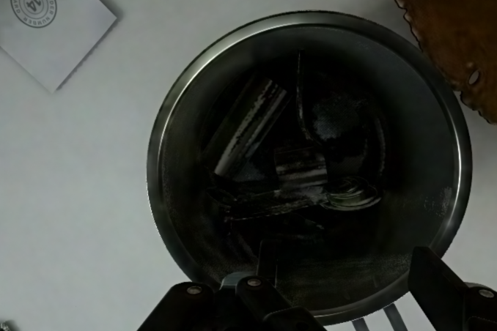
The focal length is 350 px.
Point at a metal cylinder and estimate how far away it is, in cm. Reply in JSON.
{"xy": [254, 112], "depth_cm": 24.9}
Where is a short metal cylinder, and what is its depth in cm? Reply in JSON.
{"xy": [314, 172], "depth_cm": 26.5}
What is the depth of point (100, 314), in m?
0.333
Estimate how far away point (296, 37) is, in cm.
20.0
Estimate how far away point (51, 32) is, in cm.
26.6
